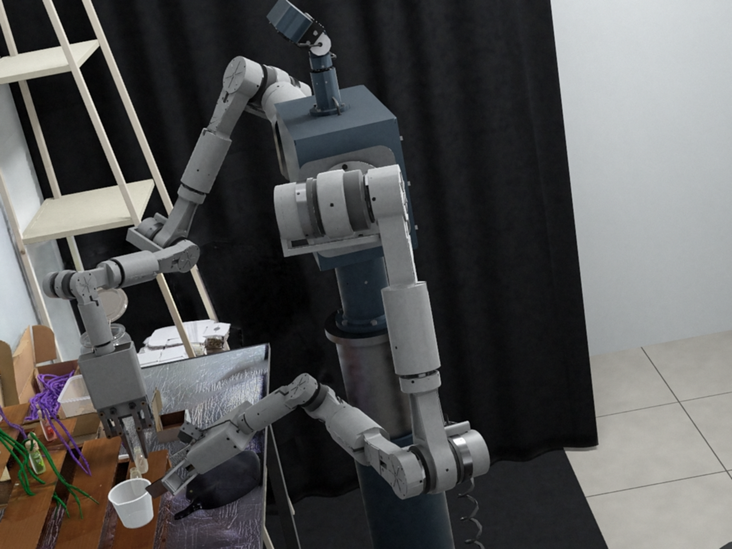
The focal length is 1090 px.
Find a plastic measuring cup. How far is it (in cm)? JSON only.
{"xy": [127, 505], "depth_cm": 180.1}
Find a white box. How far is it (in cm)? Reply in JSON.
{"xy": [197, 331], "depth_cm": 288.9}
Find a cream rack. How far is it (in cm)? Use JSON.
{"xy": [66, 212], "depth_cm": 265.8}
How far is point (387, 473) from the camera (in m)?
1.44
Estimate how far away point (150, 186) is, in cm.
273.6
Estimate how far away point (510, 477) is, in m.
3.17
